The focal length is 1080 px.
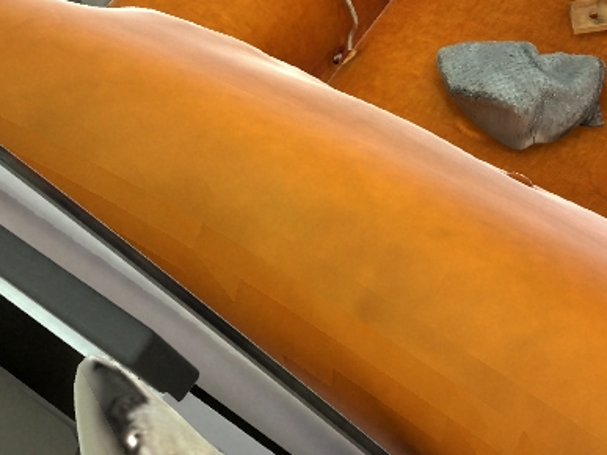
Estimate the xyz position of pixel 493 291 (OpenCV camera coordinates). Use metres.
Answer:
(0.099, 0.033, 0.560)

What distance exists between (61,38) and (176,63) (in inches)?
3.11

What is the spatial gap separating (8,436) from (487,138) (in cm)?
55.5

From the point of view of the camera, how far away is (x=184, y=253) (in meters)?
0.636

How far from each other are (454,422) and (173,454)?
0.150m

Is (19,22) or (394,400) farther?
(19,22)

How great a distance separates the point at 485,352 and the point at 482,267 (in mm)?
50

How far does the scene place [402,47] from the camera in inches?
47.95

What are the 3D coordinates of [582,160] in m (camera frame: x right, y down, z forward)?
(0.283, -0.068, 1.086)

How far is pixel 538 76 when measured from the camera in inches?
41.59

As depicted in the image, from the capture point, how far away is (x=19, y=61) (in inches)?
28.01

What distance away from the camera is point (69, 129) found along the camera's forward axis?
0.678 meters

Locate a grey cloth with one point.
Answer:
[526,82]

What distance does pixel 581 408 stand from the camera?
0.519 m

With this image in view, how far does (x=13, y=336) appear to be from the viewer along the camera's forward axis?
1640mm

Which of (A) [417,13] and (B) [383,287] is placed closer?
(B) [383,287]

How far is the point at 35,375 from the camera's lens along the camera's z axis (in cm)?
159.4

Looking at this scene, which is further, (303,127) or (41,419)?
(41,419)
